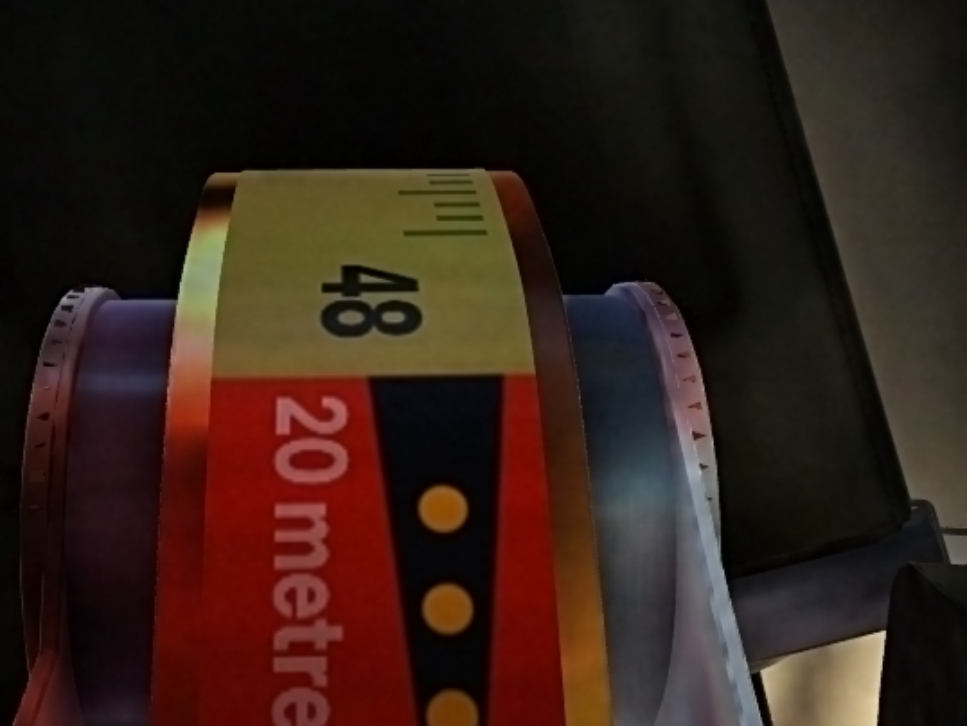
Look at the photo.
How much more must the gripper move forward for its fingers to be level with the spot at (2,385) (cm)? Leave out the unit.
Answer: 4.0
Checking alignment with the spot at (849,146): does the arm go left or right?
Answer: right
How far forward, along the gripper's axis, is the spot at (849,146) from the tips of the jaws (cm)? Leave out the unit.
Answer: 23.1
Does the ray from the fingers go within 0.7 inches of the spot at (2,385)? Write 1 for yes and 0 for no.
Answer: 0
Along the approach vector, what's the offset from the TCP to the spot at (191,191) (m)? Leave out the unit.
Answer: 0.048
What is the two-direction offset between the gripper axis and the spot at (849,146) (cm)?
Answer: right: 12.4; up: 2.6
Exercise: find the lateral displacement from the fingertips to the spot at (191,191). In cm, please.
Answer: left: 2.2
